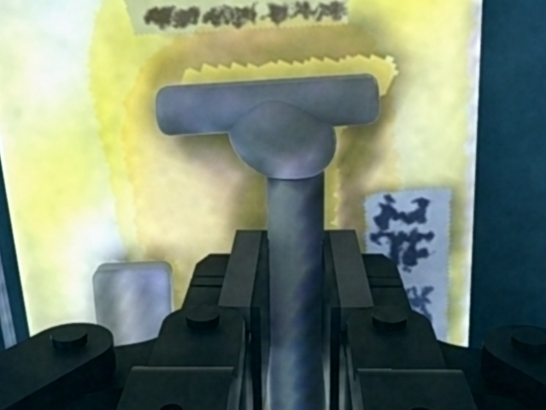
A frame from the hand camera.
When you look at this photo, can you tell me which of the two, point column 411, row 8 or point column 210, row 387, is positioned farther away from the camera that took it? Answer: point column 411, row 8
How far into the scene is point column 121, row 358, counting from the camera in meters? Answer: 0.115 m
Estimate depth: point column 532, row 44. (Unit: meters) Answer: 0.182 m
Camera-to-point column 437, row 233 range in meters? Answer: 0.157 m
